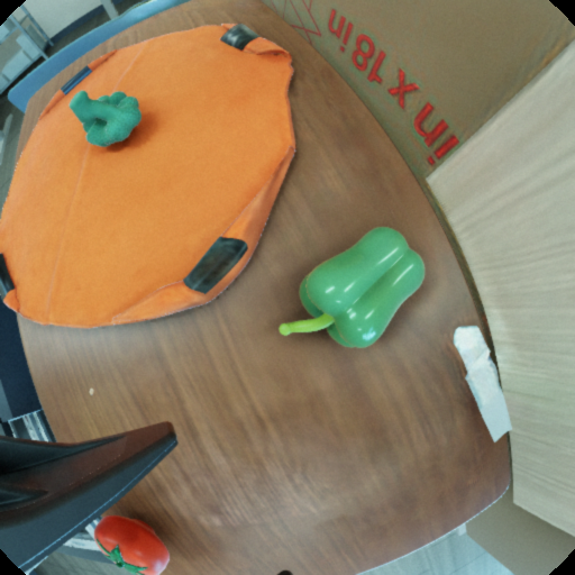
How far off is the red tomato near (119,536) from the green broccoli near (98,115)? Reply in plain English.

About 29 centimeters.

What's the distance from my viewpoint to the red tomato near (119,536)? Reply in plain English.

Close to 10 centimeters.

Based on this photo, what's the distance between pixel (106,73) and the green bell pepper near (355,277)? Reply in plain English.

33 centimeters or so.

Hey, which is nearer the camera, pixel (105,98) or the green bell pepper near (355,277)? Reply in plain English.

The green bell pepper near (355,277), by the look of it.

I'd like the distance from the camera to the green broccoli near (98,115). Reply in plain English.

Approximately 13 centimeters.

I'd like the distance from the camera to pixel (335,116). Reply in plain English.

16 centimeters from the camera.

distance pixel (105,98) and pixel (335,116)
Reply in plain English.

It comes to 18 centimeters.

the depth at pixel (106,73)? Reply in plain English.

I'd say 17 centimeters.

